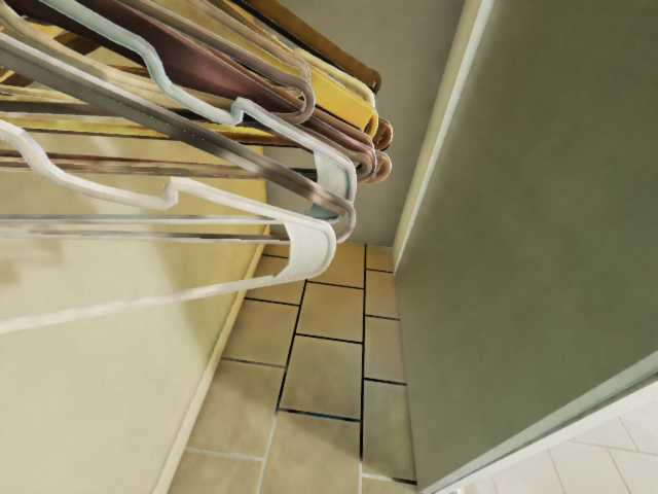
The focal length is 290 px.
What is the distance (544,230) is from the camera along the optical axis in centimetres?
50.1

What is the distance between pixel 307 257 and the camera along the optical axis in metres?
0.167

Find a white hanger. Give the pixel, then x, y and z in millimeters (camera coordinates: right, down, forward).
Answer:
(305, 244), at (-13, -1, 160)

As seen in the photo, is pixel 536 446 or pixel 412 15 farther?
pixel 412 15

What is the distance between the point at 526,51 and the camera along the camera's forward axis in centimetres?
62.4

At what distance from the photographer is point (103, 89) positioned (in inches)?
5.24

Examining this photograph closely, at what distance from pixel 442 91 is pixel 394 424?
4.148ft

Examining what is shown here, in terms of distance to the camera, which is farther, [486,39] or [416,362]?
[416,362]

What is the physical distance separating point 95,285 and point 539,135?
854mm

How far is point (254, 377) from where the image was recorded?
3.658 ft

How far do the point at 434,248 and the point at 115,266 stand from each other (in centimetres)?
91.1

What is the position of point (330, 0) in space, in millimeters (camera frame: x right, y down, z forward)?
(6, -886, 1042)

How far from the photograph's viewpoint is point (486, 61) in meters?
0.810

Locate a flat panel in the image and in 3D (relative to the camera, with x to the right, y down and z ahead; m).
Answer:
(648,392), at (0.397, 0.181, 0.360)

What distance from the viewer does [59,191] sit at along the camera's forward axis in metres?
0.421

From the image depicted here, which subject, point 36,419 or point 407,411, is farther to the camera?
point 407,411

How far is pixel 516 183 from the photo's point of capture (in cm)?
59.8

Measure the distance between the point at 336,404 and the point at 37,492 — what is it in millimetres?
805

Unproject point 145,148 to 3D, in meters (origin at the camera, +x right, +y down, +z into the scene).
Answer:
(-0.375, -0.201, 0.592)
